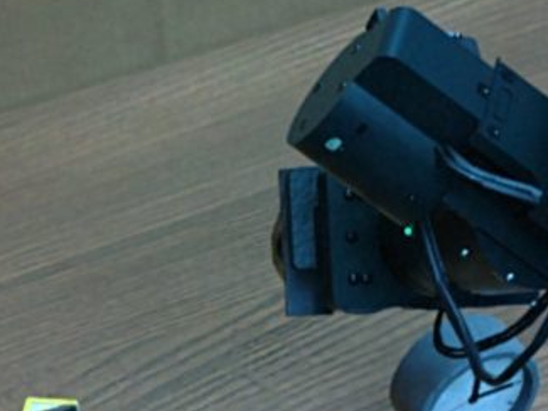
> In this picture, how far from the camera is the surface at (439, 378)? A rough figure will do.
Around 100 centimeters.
> The surface at (139, 406) is how far from the camera? A rough figure will do.
Around 112 centimeters.
> Measure the surface at (58, 288) to the surface at (49, 80), straight line. A rough figure will do.
Around 20 centimeters.
> Any idea how far the surface at (139, 304) is from the surface at (439, 378)? A rough figure will do.
Around 26 centimeters.
> Where along the depth axis is the surface at (58, 288), counting from the camera? A rough figure will do.
Around 120 centimeters.
> Does the camera see the surface at (139, 304) from a shorter distance than the surface at (189, 12)? (Y/N)
Y.
> What distance is the surface at (49, 80) from the camera at? A rough figure will do.
Around 134 centimeters.
> For this image, determine the depth of the surface at (157, 317). A rough figure will do.
Around 118 centimeters.
